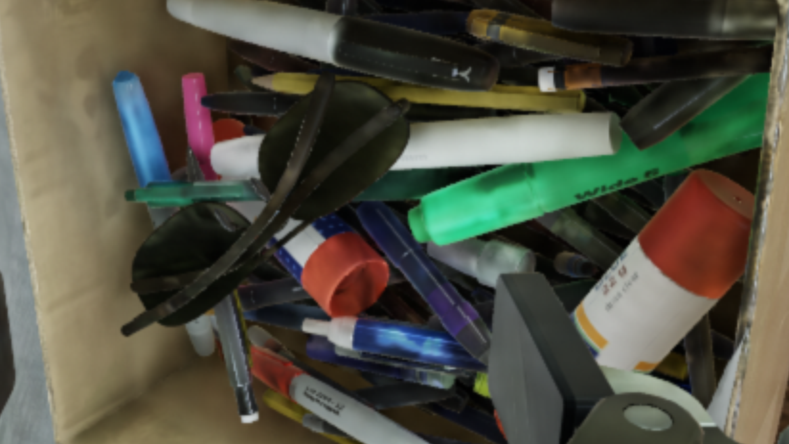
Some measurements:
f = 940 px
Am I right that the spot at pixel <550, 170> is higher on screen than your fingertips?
Yes.
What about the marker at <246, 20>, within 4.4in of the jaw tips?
No.
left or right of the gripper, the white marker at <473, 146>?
For the white marker at <473, 146>, it's right.
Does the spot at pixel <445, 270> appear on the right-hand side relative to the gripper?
Yes.
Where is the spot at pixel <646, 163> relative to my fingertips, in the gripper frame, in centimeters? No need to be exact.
The TCP reaches the spot at pixel <646, 163> after a tool-frame translation of 11cm to the right, 1cm down and 10cm forward.
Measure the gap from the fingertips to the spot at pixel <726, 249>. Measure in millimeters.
It's 142mm.
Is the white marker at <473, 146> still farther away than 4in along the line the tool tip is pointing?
Yes.
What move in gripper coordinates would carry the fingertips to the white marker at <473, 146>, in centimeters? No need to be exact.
Go 6cm to the right, 1cm down and 12cm forward.
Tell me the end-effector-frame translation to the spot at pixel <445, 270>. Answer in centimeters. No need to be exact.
The fingertips will meet the spot at pixel <445, 270> after a gripper-frame move of 7cm to the right, 7cm down and 17cm forward.
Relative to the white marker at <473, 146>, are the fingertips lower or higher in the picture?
In the picture, the fingertips appear lower than the white marker at <473, 146>.
